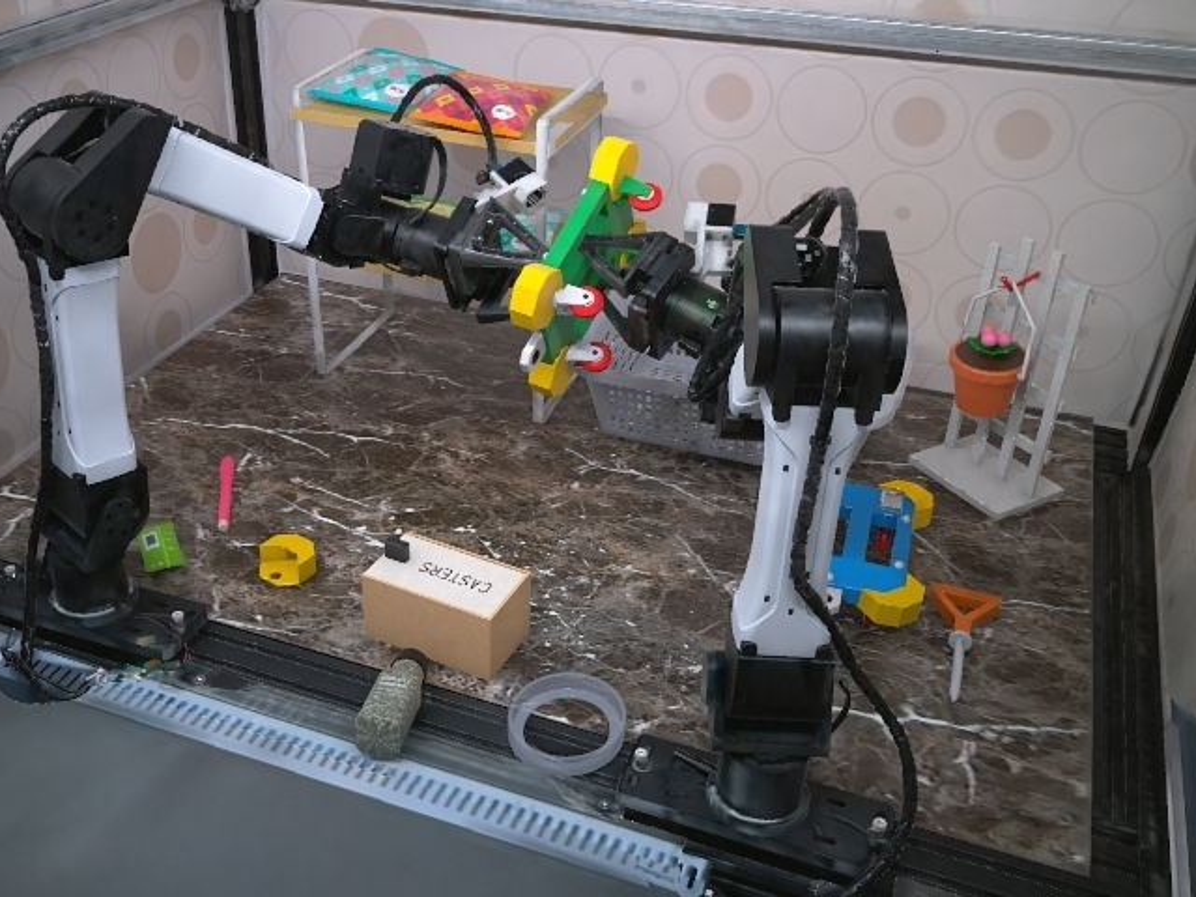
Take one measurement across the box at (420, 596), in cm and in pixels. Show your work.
Real size ≈ 16.1 cm
Edge pixels: (360, 576), (528, 632)
Size in pixels = √((528 - 360)² + (632 - 576)²) = 177 px
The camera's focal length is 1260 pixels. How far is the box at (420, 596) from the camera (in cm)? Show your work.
Depth = focal length · real size / size in pixels = 1260 · 16.1 / 177 = 114.6 cm
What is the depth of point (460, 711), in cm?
108.1
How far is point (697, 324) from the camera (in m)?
1.088
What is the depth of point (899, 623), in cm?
110.9
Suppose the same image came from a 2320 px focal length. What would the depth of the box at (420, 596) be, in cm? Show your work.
Depth = focal length · real size / size in pixels = 2320 · 16.1 / 177 = 211.0 cm
